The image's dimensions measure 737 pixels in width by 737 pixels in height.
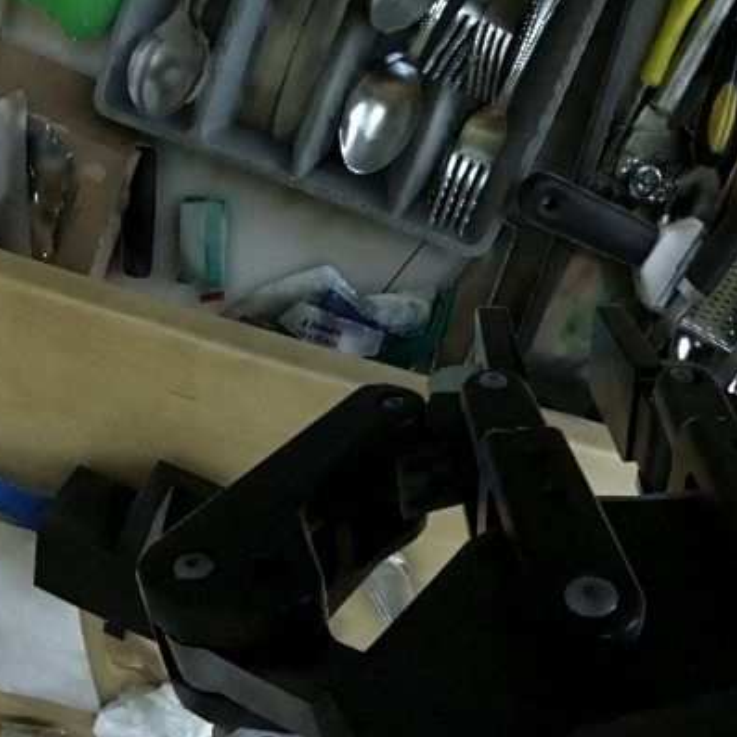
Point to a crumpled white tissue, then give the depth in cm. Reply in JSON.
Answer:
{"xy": [164, 726], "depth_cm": 37.4}

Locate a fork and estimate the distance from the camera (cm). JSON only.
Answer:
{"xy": [470, 6], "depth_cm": 36.4}

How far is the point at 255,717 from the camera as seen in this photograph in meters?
0.087

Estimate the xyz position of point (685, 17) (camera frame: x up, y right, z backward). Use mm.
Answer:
(205, 185, -349)

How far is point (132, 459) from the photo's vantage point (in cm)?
31.9

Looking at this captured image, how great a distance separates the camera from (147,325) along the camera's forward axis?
28.5 cm

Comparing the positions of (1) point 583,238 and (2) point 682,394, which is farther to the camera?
(1) point 583,238

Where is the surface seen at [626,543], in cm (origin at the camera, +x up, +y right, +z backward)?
(-2.3, 3.3, -8.6)

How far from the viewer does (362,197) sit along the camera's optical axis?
405mm

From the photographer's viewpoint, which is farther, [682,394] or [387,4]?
[387,4]

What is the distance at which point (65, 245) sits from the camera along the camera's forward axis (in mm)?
430

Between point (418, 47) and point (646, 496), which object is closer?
point (646, 496)

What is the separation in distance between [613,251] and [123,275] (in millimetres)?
327

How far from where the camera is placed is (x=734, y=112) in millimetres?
353

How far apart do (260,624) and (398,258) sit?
39.3 centimetres

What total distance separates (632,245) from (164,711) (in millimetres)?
388

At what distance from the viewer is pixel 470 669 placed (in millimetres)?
70

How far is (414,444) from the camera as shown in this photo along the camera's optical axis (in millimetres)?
116

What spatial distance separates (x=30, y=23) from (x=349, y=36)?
0.220 metres
